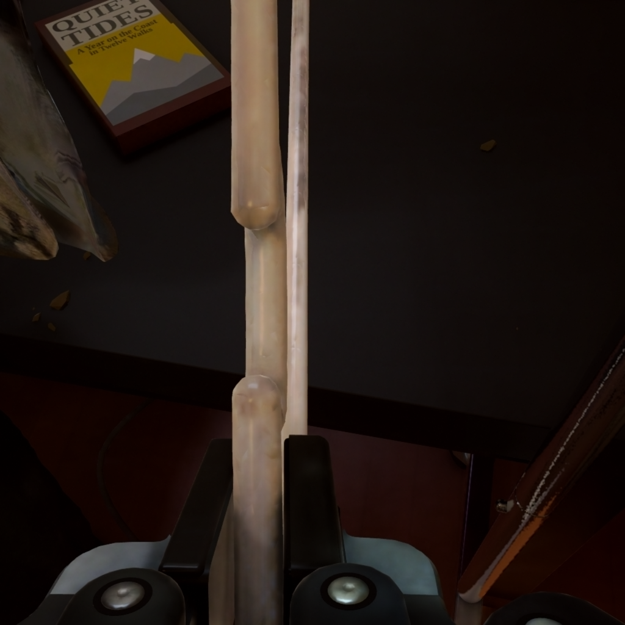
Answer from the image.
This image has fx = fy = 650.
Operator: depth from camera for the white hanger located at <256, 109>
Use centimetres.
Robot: roughly 9.0 centimetres
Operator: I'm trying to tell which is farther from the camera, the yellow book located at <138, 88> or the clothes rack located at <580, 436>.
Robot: the yellow book
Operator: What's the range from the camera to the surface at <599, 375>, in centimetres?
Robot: roughly 25.8 centimetres
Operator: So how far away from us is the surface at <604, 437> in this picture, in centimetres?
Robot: roughly 28.6 centimetres
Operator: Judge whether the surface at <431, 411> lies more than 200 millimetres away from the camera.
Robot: yes
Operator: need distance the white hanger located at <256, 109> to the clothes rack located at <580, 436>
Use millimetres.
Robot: roughly 254 millimetres
